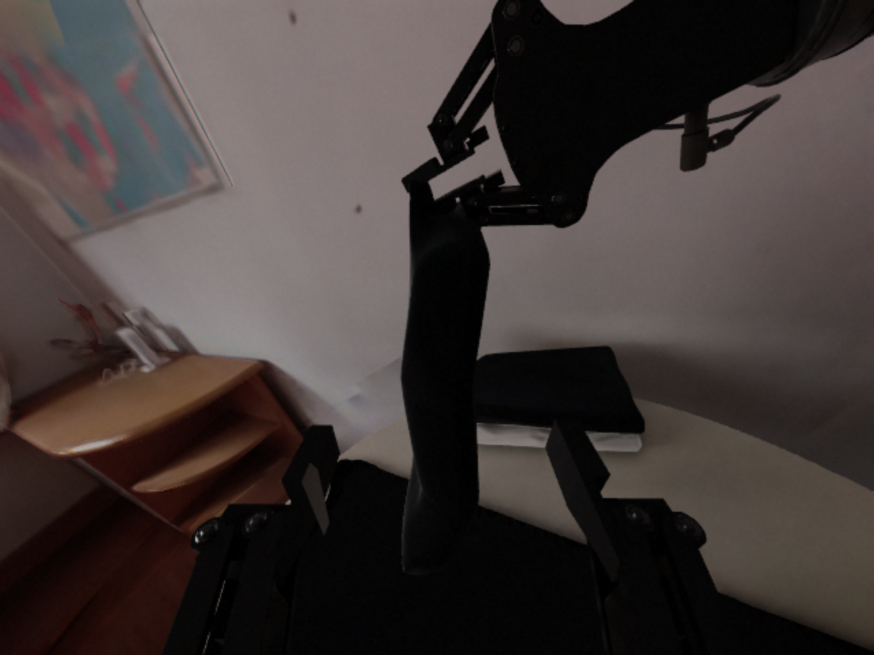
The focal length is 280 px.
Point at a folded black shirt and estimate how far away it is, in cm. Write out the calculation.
Location: (439, 438)
Opposite edges: (400, 376), (475, 379)
Apparent span = sqrt((475 - 400)^2 + (379 - 376)^2) = 75 px
True span ≈ 3.9 cm
Distance from the camera = focal length * true span / apparent span = 280 * 3.9 / 75 = 14.6 cm
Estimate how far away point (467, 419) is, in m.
0.144
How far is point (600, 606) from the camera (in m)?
0.063
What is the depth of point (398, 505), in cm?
36.7
